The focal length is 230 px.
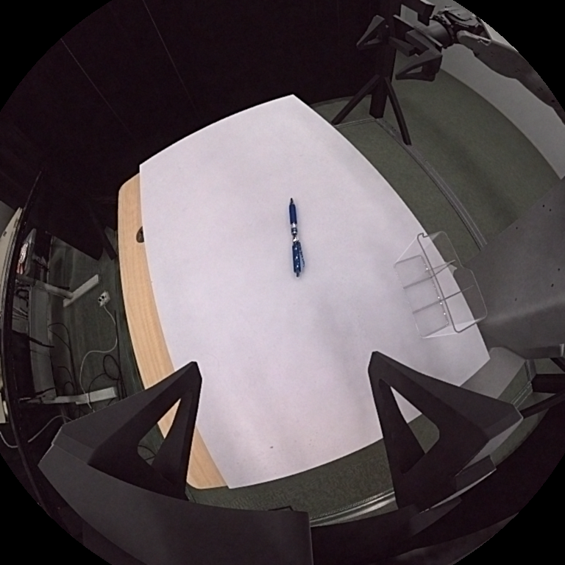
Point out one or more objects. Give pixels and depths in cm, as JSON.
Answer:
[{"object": "blue click pen", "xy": [293, 220], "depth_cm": 36.6}, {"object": "clear pen holder", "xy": [448, 293], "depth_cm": 27.7}]

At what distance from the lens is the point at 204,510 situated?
0.026m

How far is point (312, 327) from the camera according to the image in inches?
12.80

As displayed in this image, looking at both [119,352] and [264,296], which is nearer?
[264,296]

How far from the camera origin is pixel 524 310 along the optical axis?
0.597 ft

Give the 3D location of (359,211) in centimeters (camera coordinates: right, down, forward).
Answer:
(13.4, -12.4, 36.9)

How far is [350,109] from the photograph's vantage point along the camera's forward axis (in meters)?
1.181

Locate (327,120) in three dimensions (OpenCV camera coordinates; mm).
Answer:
(329, -1180, 1341)

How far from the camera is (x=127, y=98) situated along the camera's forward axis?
672mm

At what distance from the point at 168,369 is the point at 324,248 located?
346 mm

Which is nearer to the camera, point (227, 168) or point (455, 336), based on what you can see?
point (455, 336)

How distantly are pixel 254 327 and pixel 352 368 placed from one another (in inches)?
6.20

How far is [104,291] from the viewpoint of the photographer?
3.750 ft

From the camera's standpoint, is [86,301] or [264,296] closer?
[264,296]

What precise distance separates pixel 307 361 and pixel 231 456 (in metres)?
0.201

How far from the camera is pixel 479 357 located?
26.7 cm

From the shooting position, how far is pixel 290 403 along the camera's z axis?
0.974 ft

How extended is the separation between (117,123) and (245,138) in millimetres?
1037
